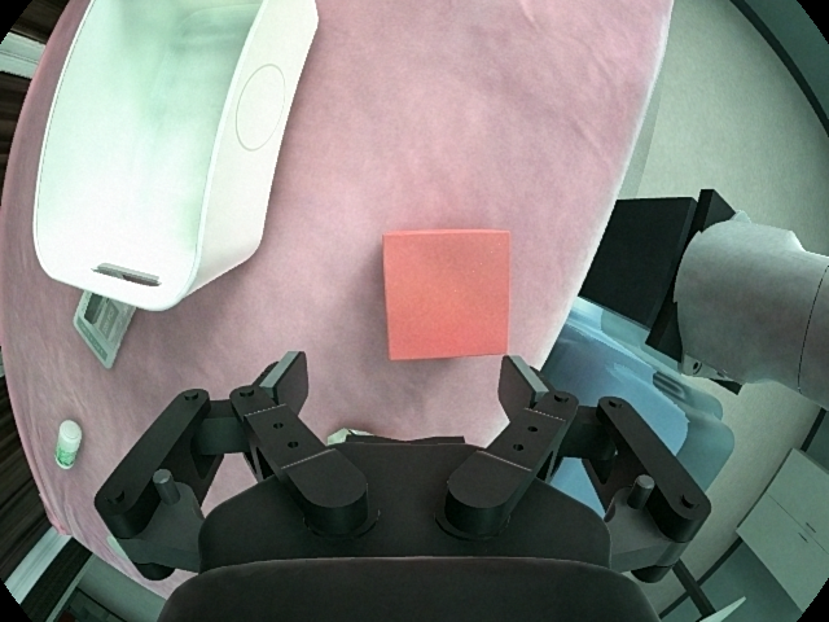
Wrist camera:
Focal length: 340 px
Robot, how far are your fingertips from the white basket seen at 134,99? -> 307 mm.
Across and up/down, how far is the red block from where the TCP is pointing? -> Right by 28 mm, up by 35 mm.
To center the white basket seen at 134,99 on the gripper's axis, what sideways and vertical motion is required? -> Left by 227 mm, up by 190 mm.
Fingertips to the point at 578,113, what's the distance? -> 243 mm.
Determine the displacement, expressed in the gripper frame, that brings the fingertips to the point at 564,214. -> Right by 127 mm, up by 76 mm, forward by 112 mm.
